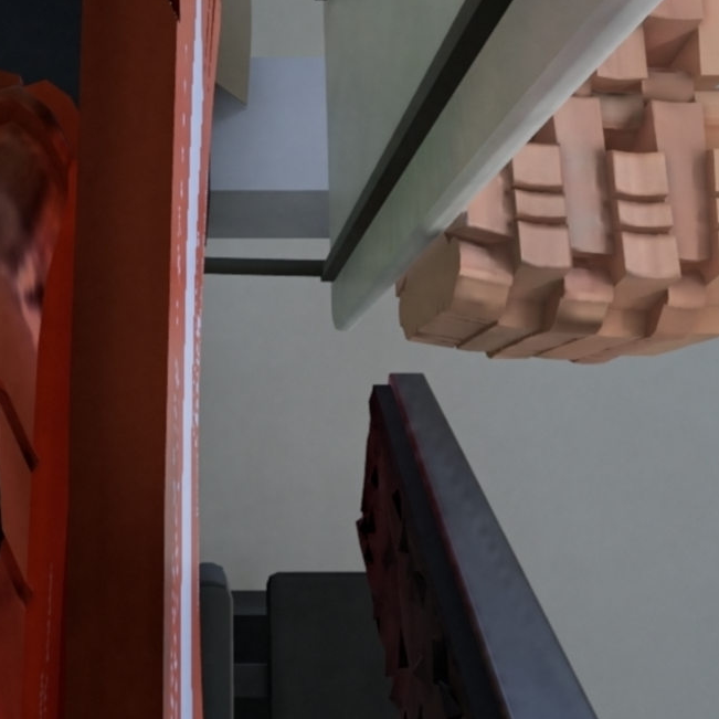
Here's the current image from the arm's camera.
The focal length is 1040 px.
Would the spot at (3,291) remain out ahead of the end effector after it moves 16 centimetres forward? (yes/no)
No
Which way should the end effector shift to line up with the spot at (3,291), left or right?
Left
